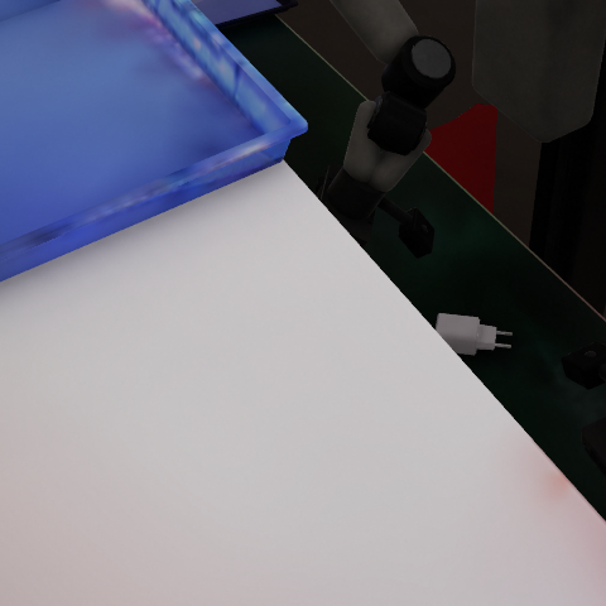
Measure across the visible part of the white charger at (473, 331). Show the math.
True size ≈ 4.4 cm
Opposite edges: (471, 354), (475, 317)
Apparent size = sqrt((475 - 471)^2 + (354 - 317)^2) = 37 px
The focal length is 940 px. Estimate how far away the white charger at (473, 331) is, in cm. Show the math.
Distance = focal length * true size / apparent size = 940 * 4.4 / 37 = 111.8 cm
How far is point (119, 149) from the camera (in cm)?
71.5
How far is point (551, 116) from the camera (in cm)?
120.6
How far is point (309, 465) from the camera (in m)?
0.517
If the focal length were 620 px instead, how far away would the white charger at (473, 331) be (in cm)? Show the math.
Distance = focal length * true size / apparent size = 620 * 4.4 / 37 = 73.7 cm
